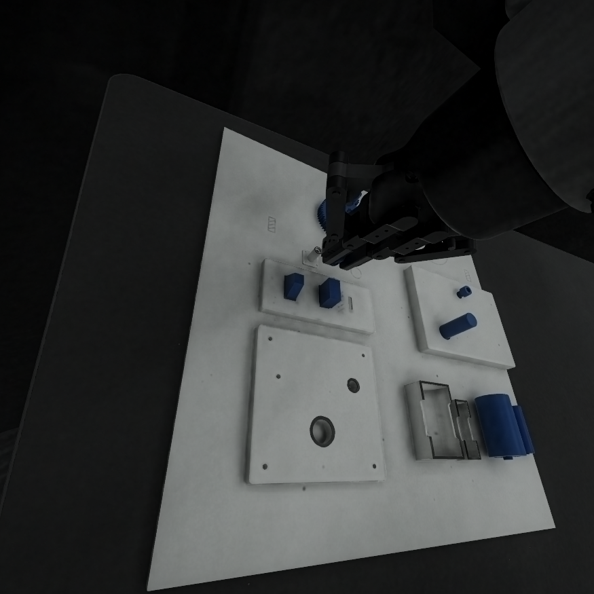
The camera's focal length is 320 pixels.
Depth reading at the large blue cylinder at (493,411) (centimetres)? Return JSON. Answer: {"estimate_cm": 31.4}
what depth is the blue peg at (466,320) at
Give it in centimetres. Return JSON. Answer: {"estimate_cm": 32.0}
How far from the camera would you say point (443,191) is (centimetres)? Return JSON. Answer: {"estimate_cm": 15.3}
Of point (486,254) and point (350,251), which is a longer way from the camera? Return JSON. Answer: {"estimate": "point (486,254)"}
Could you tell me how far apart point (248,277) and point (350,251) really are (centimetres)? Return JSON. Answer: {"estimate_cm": 9.0}
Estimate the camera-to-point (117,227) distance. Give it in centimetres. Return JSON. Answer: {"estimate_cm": 25.8}
